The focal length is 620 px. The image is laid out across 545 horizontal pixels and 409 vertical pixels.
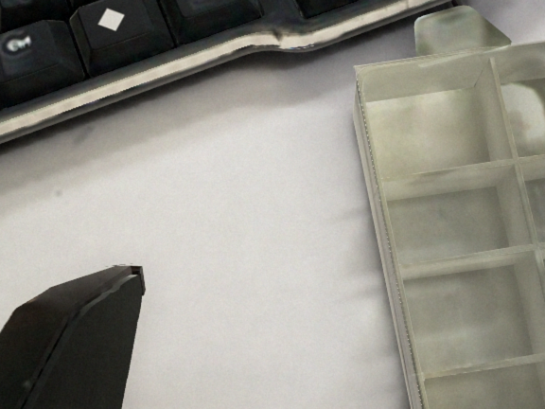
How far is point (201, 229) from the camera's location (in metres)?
0.164

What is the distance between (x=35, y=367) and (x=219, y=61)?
0.382ft

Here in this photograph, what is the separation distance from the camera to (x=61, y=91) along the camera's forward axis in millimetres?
158

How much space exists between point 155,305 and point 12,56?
71 millimetres

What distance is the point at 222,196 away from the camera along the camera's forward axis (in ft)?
0.546

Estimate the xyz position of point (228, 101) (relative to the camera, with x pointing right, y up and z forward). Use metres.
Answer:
(-0.012, 0.029, 0.174)

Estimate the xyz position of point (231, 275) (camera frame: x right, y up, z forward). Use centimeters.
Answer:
(-1.1, -1.8, 16.0)

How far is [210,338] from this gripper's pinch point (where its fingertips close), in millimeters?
63

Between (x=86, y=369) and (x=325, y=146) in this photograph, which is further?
(x=325, y=146)

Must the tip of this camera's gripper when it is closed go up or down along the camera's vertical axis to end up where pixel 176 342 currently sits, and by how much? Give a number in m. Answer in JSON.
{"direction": "down", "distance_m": 0.022}

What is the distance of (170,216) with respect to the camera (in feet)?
0.542

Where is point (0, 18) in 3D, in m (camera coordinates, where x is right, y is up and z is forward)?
(-0.070, 0.048, 0.162)

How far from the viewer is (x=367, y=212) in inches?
6.49

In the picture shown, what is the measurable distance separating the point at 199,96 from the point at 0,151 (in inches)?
2.19

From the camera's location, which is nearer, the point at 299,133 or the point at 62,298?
the point at 62,298

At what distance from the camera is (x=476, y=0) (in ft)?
0.599

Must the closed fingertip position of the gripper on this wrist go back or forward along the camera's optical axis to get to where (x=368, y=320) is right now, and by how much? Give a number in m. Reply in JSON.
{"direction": "forward", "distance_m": 0.049}

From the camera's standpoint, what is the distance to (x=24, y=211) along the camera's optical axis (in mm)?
166

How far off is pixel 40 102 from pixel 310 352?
9.2 centimetres

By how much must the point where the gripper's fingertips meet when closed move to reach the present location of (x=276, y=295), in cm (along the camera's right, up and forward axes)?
(-1.9, -1.1, 5.1)

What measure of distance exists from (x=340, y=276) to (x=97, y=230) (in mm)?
64

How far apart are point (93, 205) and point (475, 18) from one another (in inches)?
4.29

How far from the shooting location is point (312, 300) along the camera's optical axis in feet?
0.520

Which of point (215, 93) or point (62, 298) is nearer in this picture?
point (62, 298)

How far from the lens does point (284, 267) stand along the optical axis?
0.161 meters
